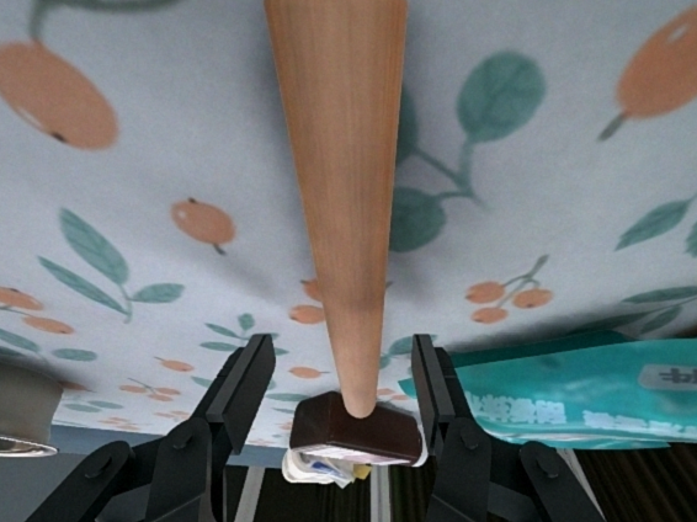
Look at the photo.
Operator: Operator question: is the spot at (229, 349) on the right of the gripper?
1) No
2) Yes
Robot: 1
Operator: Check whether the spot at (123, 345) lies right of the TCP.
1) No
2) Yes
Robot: 1
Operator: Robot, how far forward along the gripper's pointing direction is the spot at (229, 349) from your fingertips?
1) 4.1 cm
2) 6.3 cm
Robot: 1
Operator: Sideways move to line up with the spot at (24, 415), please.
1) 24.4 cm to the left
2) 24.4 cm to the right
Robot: 1
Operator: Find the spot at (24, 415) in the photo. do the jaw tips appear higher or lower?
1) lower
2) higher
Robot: 2
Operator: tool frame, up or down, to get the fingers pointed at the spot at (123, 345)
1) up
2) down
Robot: 2
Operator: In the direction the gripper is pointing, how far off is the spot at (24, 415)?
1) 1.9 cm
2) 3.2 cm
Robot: 2
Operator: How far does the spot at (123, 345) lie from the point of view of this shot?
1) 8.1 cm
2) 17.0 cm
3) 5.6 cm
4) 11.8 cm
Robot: 2
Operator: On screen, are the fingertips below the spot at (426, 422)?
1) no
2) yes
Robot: 1
